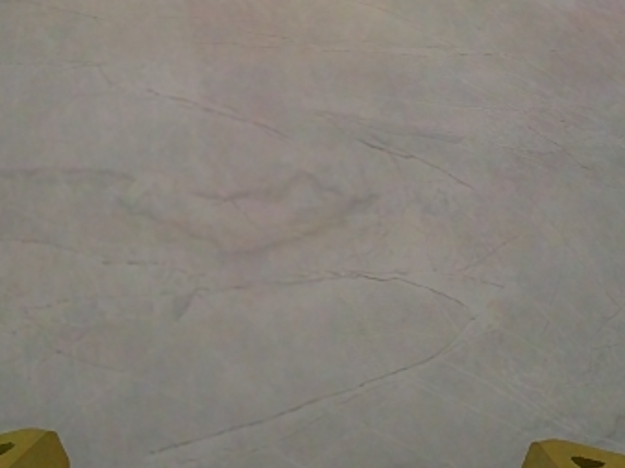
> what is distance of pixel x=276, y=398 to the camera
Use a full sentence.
The depth at pixel x=276, y=398 is 17.2 cm.
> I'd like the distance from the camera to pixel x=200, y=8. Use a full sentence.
Along the camera's viewing axis, pixel x=200, y=8 is 27.8 cm out.
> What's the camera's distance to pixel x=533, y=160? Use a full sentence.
Along the camera's viewing axis, pixel x=533, y=160 is 23.2 cm out.
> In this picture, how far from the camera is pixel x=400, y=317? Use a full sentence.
The camera sees pixel x=400, y=317 at a depth of 19.0 cm.
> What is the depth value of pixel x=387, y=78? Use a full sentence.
Pixel x=387, y=78 has a depth from the camera of 25.4 cm.
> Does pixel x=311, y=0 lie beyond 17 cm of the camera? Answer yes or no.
Yes
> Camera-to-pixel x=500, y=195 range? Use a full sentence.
The distance between the lens and pixel x=500, y=195 is 22.0 cm.
